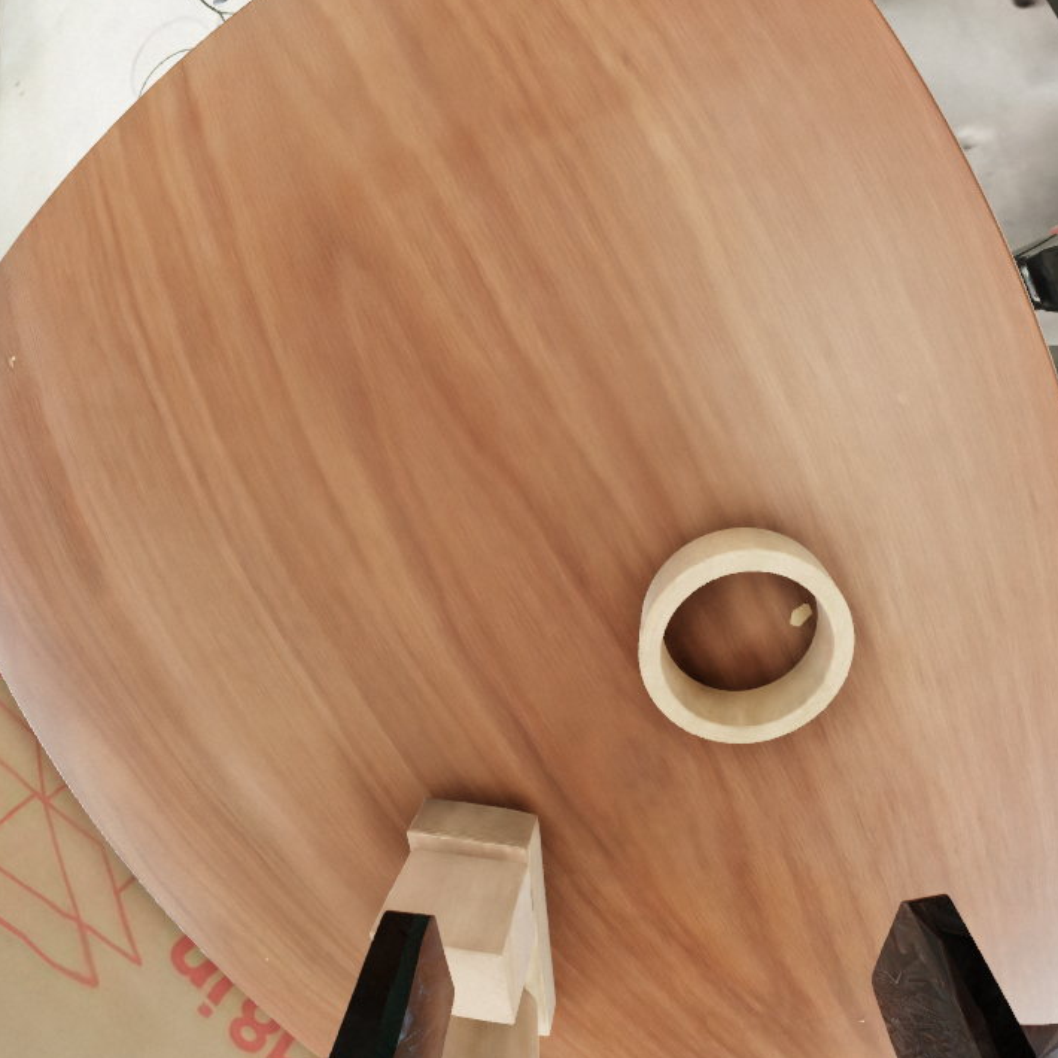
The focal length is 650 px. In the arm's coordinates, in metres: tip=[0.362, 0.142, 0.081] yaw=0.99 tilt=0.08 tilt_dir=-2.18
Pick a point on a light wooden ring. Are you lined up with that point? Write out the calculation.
Light wooden ring: pixel (820, 671)
Going straight down, the gripper lands at: (669, 729)
Error right in the image ≈ 0.029 m
Error up in the image ≈ 0.021 m
Image right, in the arm's axes = (cos(yaw), sin(yaw)) = (cos(0.99), sin(0.99)) = (0.549, 0.836)
Image up, in the arm's axes = (-sin(yaw), cos(yaw)) = (-0.836, 0.549)
Move = error right · image right + error up · image up = 0.029 · (0.549, 0.836) + 0.021 · (-0.836, 0.549) = (-0.002, 0.036) m
Target = tip + move = (0.362, 0.142) + (-0.002, 0.036) = (0.360, 0.178) m
Distance to move = √((-0.002)² + 0.036²) = 0.036 m
Lined up (within 0.02 m)? 0.036 ≥ 0.02, so no
